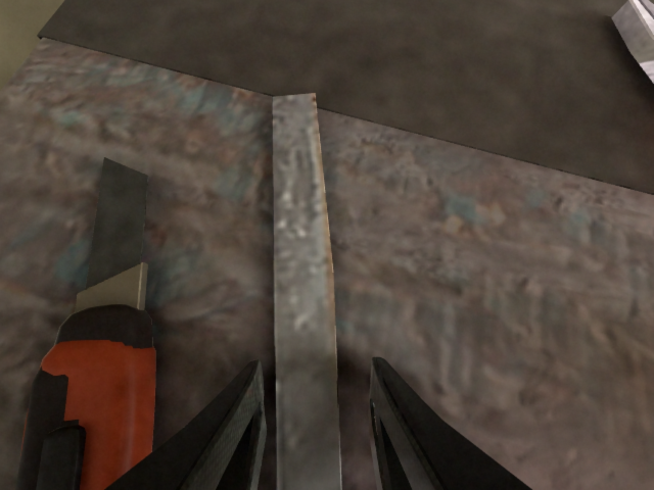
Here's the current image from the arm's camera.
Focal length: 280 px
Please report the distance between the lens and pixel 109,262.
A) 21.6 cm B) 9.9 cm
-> B
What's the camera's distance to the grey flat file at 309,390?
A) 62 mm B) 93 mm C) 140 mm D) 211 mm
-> B
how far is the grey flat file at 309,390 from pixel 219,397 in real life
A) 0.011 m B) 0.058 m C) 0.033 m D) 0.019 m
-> C
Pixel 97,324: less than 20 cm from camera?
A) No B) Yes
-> B
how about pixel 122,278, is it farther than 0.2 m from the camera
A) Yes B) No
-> B
